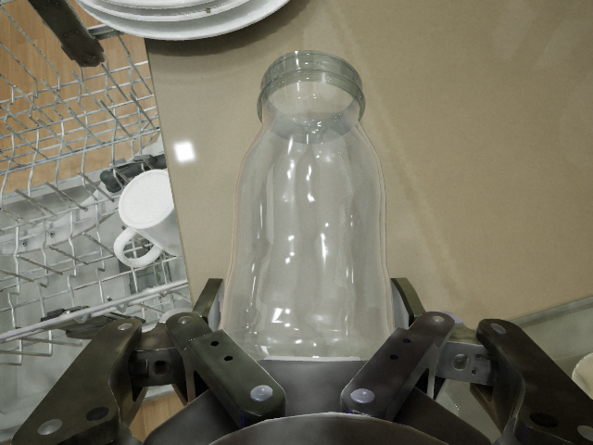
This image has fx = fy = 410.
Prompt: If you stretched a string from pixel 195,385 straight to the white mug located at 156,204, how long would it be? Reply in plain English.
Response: 39.5 centimetres

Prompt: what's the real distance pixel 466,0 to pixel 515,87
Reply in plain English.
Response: approx 8.3 centimetres

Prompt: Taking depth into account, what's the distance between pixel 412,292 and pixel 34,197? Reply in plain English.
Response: The distance is about 113.0 centimetres.

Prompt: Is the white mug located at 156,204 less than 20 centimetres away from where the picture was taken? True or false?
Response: False.

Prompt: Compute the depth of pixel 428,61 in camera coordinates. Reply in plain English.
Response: 28.2 centimetres from the camera.

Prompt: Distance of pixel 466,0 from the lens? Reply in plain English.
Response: Maybe 30.2 centimetres.

